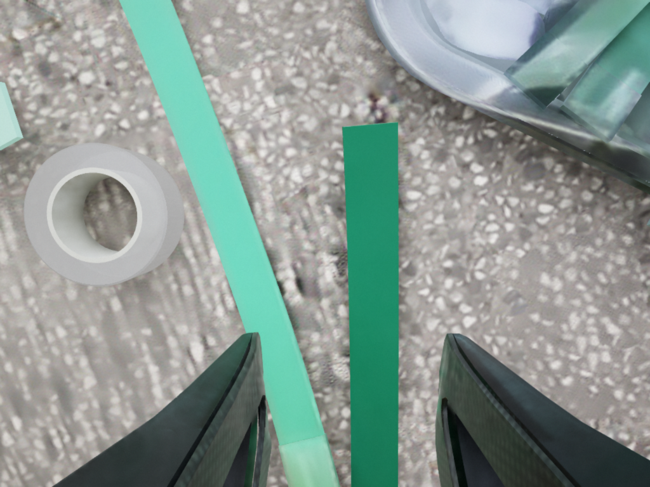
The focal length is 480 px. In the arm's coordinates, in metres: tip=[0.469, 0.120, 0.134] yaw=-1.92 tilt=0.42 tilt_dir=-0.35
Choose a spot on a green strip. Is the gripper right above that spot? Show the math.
Green strip: pixel (378, 387)
Where the gripper would land: (338, 297)
Error right in the picture ≈ 0.013 m
Error up in the picture ≈ -0.029 m
Picture right, in the arm's axes = (cos(yaw), sin(yaw)) = (cos(-1.92), sin(-1.92)) = (-0.342, -0.940)
Picture up, in the arm's axes = (-sin(yaw), cos(yaw)) = (0.940, -0.342)
Move = error right · picture right + error up · picture up = 0.013 · (-0.342, -0.940) + (-0.029) · (0.940, -0.342) = (-0.032, -0.002) m
Target = tip + move = (0.469, 0.120) + (-0.032, -0.002) = (0.437, 0.118) m
Length of the move = √((-0.032)² + (-0.002)²) = 0.032 m
Lined up (within 0.02 m)? 0.032 ≥ 0.02, so no
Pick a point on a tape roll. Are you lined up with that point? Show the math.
Tape roll: pixel (70, 257)
Where the gripper would land: (338, 297)
Error right in the picture ≈ -0.078 m
Error up in the picture ≈ 0.015 m
Picture right, in the arm's axes = (cos(yaw), sin(yaw)) = (cos(-1.92), sin(-1.92)) = (-0.342, -0.940)
Picture up, in the arm's axes = (-sin(yaw), cos(yaw)) = (0.940, -0.342)
Move = error right · picture right + error up · picture up = -0.078 · (-0.342, -0.940) + 0.015 · (0.940, -0.342) = (0.041, 0.068) m
Target = tip + move = (0.469, 0.120) + (0.041, 0.068) = (0.510, 0.188) m
Length of the move = √(0.041² + 0.068²) = 0.079 m
Lined up (within 0.02 m)? 0.079 ≥ 0.02, so no
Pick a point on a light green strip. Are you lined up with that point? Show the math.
Light green strip: pixel (150, 35)
Where the gripper would land: (338, 297)
Error right in the picture ≈ -0.059 m
Error up in the picture ≈ 0.082 m
Picture right, in the arm's axes = (cos(yaw), sin(yaw)) = (cos(-1.92), sin(-1.92)) = (-0.342, -0.940)
Picture up, in the arm's axes = (-sin(yaw), cos(yaw)) = (0.940, -0.342)
Move = error right · picture right + error up · picture up = -0.059 · (-0.342, -0.940) + 0.082 · (0.940, -0.342) = (0.097, 0.027) m
Target = tip + move = (0.469, 0.120) + (0.097, 0.027) = (0.566, 0.147) m
Length of the move = √(0.097² + 0.027²) = 0.101 m
Lined up (within 0.02 m)? 0.101 ≥ 0.02, so no
